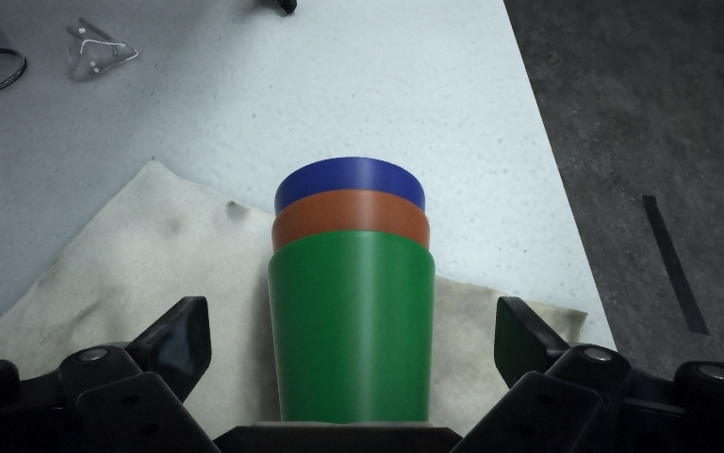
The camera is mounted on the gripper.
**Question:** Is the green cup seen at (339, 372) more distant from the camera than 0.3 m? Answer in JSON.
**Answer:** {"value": false}

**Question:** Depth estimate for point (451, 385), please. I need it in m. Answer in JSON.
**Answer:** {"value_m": 0.214}

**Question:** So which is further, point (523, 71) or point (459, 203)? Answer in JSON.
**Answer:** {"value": "point (523, 71)"}

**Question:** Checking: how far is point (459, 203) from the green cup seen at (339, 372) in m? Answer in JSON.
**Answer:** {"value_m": 0.170}

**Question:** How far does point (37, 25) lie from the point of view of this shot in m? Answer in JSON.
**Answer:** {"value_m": 0.441}

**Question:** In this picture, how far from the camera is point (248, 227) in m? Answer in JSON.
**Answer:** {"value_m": 0.273}

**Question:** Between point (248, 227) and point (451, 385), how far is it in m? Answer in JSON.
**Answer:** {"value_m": 0.148}

